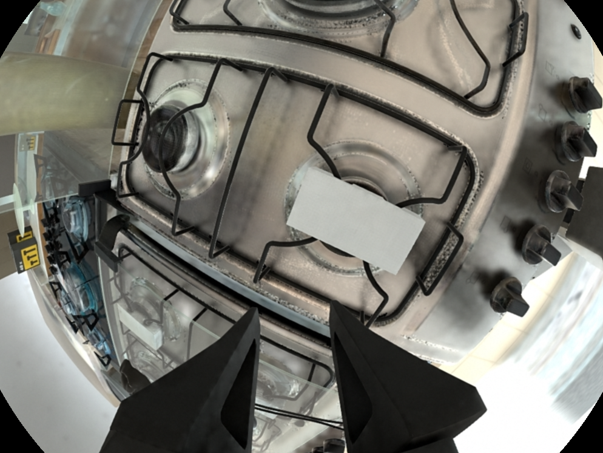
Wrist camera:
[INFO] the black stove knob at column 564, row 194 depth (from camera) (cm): 11.7
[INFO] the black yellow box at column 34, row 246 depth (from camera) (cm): 85.2
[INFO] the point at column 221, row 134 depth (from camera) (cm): 21.7
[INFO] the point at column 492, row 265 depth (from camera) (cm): 18.1
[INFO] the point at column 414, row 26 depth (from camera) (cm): 14.7
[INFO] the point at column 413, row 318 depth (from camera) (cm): 21.5
